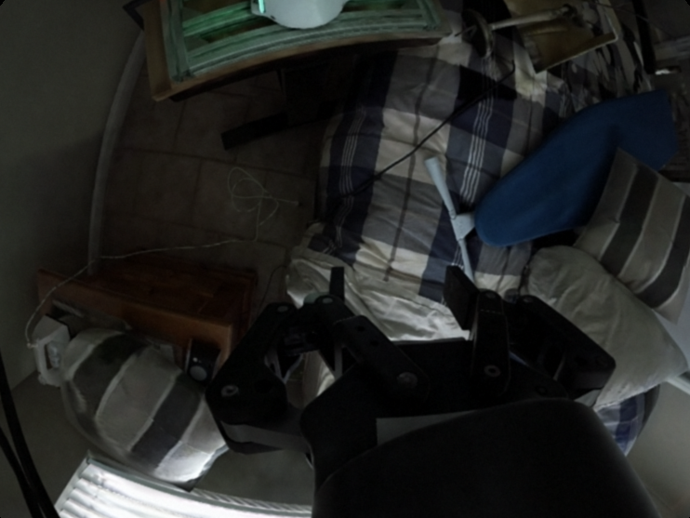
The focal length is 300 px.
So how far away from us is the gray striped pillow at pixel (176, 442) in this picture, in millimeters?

450 millimeters

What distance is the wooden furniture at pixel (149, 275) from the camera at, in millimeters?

913 millimeters

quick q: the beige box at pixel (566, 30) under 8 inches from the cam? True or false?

false

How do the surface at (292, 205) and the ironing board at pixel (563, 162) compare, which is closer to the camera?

the ironing board at pixel (563, 162)

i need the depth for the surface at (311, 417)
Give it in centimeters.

6.8 centimeters

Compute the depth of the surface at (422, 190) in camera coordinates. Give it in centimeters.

60.3 centimeters

